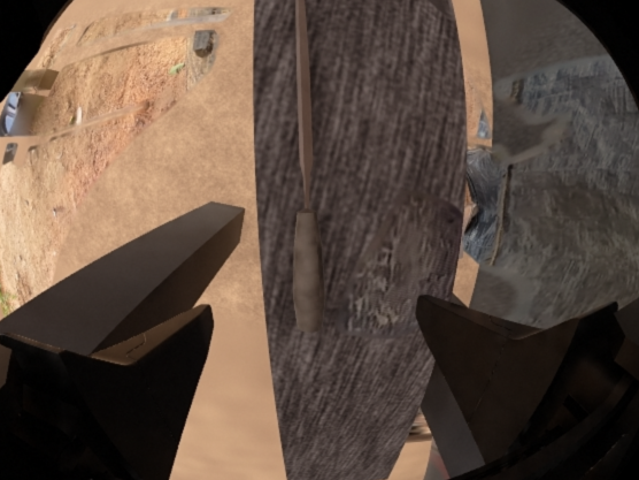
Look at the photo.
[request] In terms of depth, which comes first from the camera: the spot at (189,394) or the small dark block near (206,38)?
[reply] spot at (189,394)
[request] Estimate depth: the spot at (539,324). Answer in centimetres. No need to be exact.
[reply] 54
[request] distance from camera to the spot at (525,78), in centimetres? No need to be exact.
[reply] 64
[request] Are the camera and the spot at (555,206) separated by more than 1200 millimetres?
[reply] no
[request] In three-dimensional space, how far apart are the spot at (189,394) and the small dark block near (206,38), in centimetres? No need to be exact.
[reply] 115
